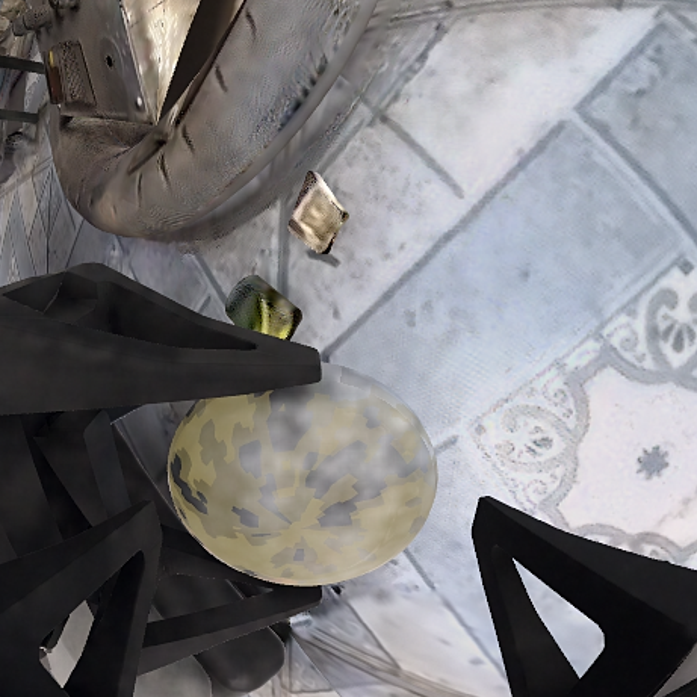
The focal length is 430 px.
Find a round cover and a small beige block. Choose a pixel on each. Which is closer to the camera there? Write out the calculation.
Round cover: pixel (280, 451), depth: about 9.6 cm
Small beige block: pixel (328, 216), depth: about 25.7 cm
Comparison: 9.6 < 25.7
Closer: round cover
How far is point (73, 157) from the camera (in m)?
0.34
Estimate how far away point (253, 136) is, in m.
0.23
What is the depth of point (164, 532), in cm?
14.4
